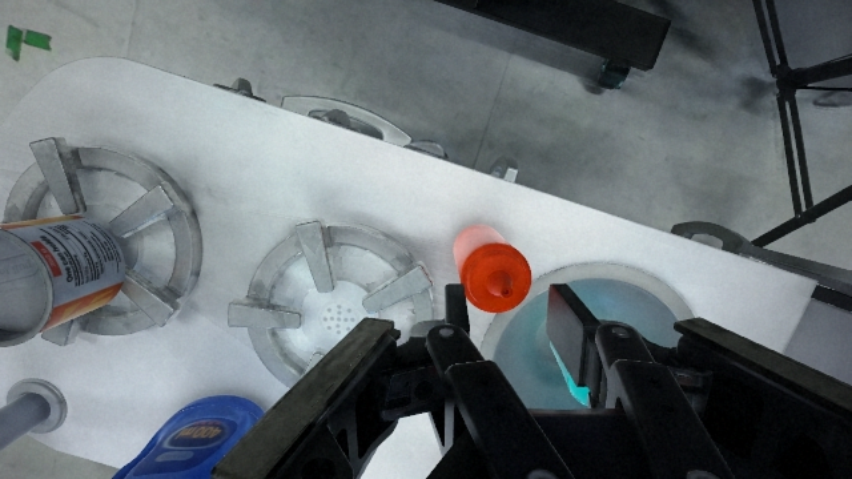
Prompt: closest to fingertips? pixel 443,161 / the labelled can at 84,273
Format: JSON
Response: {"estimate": "pixel 443,161"}

Prompt: alignment move for pixel 63,317? I need it in cm. Round it. Format: JSON Use signs: + is right and up.
Response: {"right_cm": -24, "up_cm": -4}

Prompt: How far ahead of the fingertips is pixel 160,298, measured along the gripper's pointing direction? I need it in cm. Round it. Format: JSON
Response: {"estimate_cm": 10}

Prompt: how far left-right is pixel 160,298 relative to the hand
I need it in cm. Round it. Format: JSON Count right as positive.
Response: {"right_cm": -21}

